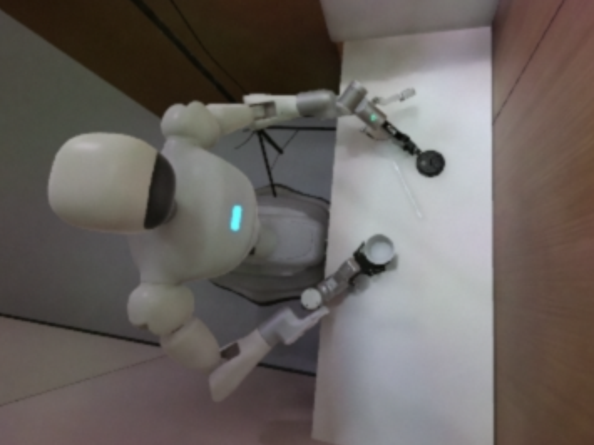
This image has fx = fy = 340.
Q1. How far would I have to move to get from pixel x=114, y=0 to pixel x=40, y=14 in a straight line? [centimetres] Digits only.
A1. 34

Q2. Taking depth into account, what's the distance between pixel x=352, y=348 and pixel x=116, y=209? [centimetres] Digits only.
A2. 80

Q3. For pixel x=116, y=209 and pixel x=40, y=14, which is farther from the camera?
A3. pixel x=40, y=14

